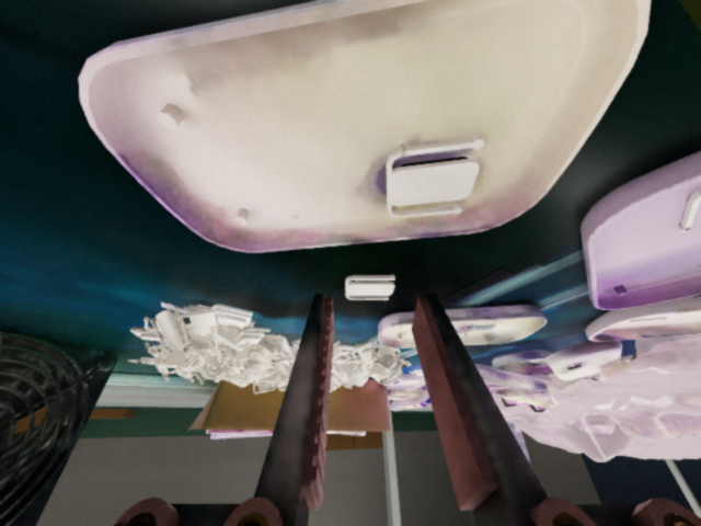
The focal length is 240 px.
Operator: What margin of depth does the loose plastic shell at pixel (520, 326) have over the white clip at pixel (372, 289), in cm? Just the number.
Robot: 4.4
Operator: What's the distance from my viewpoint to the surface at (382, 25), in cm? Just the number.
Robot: 3.6
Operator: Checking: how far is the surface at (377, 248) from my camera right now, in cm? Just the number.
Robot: 8.5
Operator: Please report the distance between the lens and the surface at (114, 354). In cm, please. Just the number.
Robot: 20.1
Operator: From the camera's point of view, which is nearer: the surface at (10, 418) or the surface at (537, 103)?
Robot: surface at (537, 103)
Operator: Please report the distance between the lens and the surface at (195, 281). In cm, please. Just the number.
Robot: 10.3
